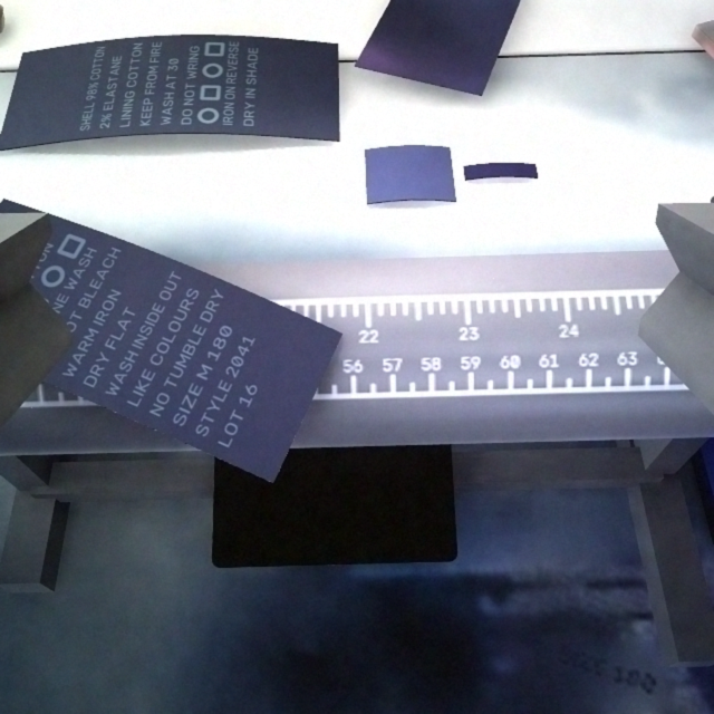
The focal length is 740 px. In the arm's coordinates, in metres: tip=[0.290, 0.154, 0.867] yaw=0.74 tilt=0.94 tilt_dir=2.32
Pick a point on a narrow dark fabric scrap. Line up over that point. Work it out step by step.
Narrow dark fabric scrap: at (497, 169)
Going straight down, the gripper lands at: (369, 704)
Error right in the picture ≈ 0.039 m
Error up in the picture ≈ 0.070 m
Picture right, in the arm's axes = (cos(yaw), sin(yaw)) = (cos(0.74), sin(0.74)) = (0.738, 0.674)
Picture up, in the arm's axes = (-sin(yaw), cos(yaw)) = (-0.674, 0.738)
Move = error right × picture right + error up × picture up = 0.039 × (0.738, 0.674) + 0.070 × (-0.674, 0.738) = (-0.018, 0.078) m
New position = tip + move = (0.290, 0.154) + (-0.018, 0.078) = (0.272, 0.232) m
Distance to move = √((-0.018)² + 0.078²) = 0.080 m
Lined up before moving (within 0.02 m)? 0.080 ≥ 0.02, so no
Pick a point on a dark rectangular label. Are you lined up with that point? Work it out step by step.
Dark rectangular label: at (136, 312)
Going straight down, the gripper lands at: (369, 704)
Error right in the picture ≈ -0.054 m
Error up in the picture ≈ 0.025 m
Picture right, in the arm's axes = (cos(yaw), sin(yaw)) = (cos(0.74), sin(0.74)) = (0.738, 0.674)
Picture up, in the arm's axes = (-sin(yaw), cos(yaw)) = (-0.674, 0.738)
Move = error right × picture right + error up × picture up = -0.054 × (0.738, 0.674) + 0.025 × (-0.674, 0.738) = (-0.057, -0.018) m
New position = tip + move = (0.290, 0.154) + (-0.057, -0.018) = (0.233, 0.136) m
Distance to move = √((-0.057)² + (-0.018)²) = 0.060 m
Lined up (within 0.02 m)? 0.060 ≥ 0.02, so no
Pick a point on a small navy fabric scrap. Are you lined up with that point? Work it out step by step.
Small navy fabric scrap: at (418, 164)
Going straight down, the gripper lands at: (369, 704)
Error right in the picture ≈ 0.017 m
Error up in the picture ≈ 0.072 m
Picture right, in the arm's axes = (cos(yaw), sin(yaw)) = (cos(0.74), sin(0.74)) = (0.738, 0.674)
Picture up, in the arm's axes = (-sin(yaw), cos(yaw)) = (-0.674, 0.738)
Move = error right × picture right + error up × picture up = 0.017 × (0.738, 0.674) + 0.072 × (-0.674, 0.738) = (-0.036, 0.065) m
New position = tip + move = (0.290, 0.154) + (-0.036, 0.065) = (0.254, 0.219) m
Distance to move = √((-0.036)² + 0.065²) = 0.074 m
Lined up (within 0.02 m)? 0.074 ≥ 0.02, so no
